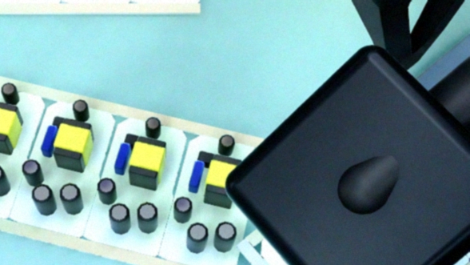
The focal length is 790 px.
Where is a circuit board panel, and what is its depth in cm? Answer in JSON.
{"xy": [73, 146], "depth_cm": 30.2}
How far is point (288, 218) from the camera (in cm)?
15.3
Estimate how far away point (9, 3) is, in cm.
34.1
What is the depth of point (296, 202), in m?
0.153
